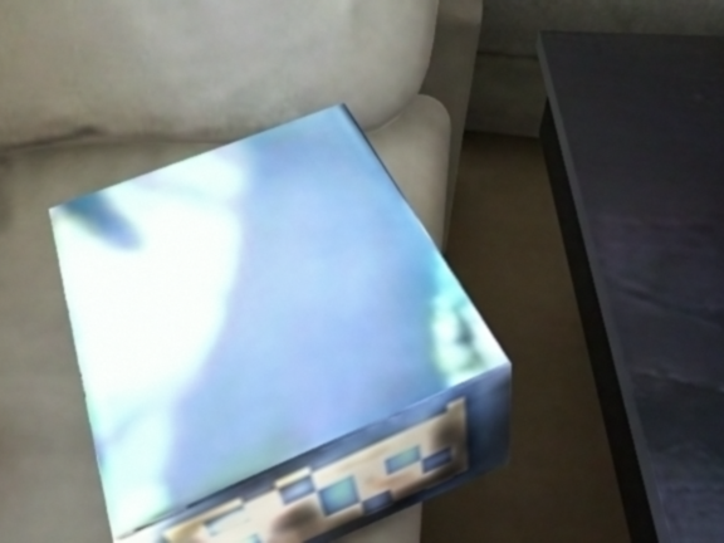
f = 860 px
Nearer to camera: the spot at (575, 240), or the spot at (458, 450)? Return JSON. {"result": "spot at (458, 450)"}
Check whether the blue box at (329, 503) lies at a greater depth than the spot at (700, 76). Return JSON. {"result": false}
Work out how far the spot at (360, 427) is from the camera's viewpoint. I need it in millimetres. Return JSON. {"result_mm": 521}
From the camera, how far is the spot at (289, 179), in millimetres? Return JSON. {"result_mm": 681}
Is the spot at (536, 299) farther from the camera than the spot at (436, 361), or is it the other way around? Return JSON. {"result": "spot at (536, 299)"}
